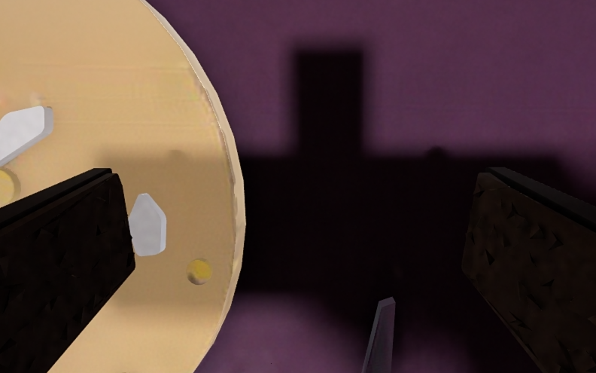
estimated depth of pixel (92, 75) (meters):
0.121
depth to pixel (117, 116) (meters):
0.121
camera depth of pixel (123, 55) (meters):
0.120
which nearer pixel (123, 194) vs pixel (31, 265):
pixel (31, 265)
